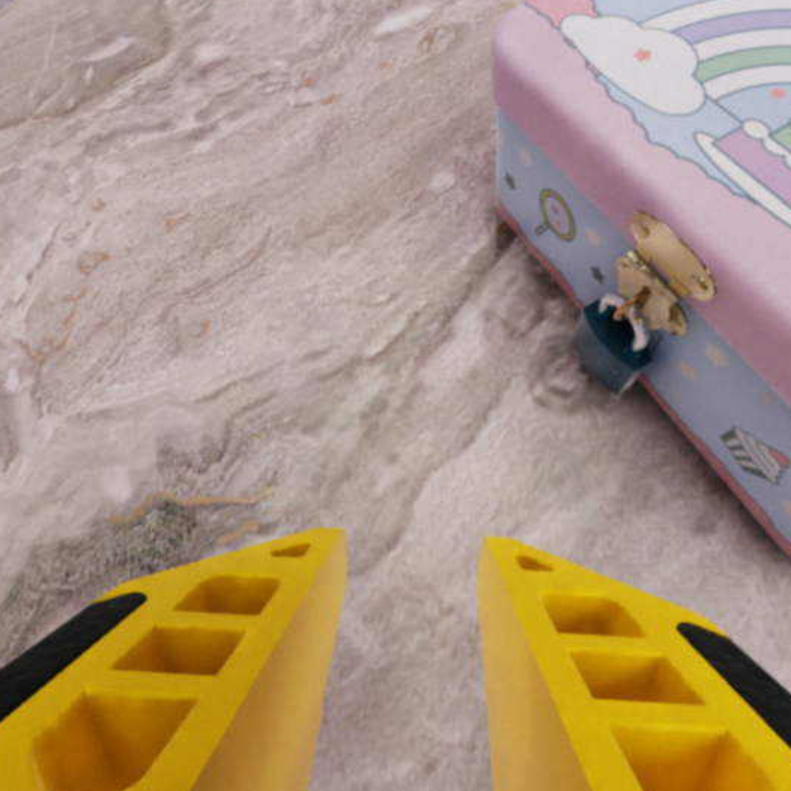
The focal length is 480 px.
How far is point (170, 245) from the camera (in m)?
0.221
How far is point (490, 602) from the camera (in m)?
0.079
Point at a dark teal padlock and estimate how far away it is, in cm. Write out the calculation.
Location: (611, 339)
Opposite edges: (583, 309), (644, 369)
Apparent size = sqrt((644 - 583)^2 + (369 - 309)^2) = 86 px
Real size ≈ 2.5 cm
Depth = focal length * real size / apparent size = 480 * 2.5 / 86 = 14.0 cm
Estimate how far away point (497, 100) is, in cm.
14.4
